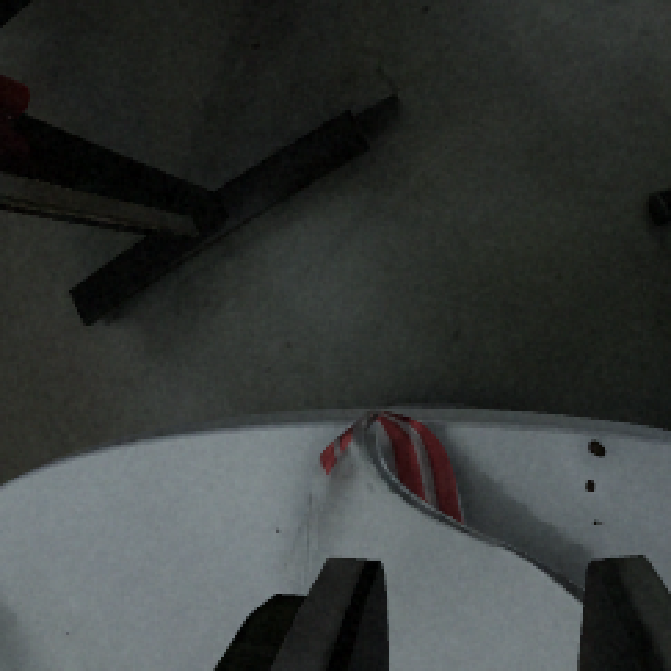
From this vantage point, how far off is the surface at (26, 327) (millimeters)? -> 1110
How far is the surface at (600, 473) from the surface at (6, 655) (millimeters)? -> 376
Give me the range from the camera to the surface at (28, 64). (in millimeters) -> 1062
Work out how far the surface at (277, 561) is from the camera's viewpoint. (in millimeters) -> 258
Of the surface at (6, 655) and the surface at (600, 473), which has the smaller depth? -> surface at (600, 473)
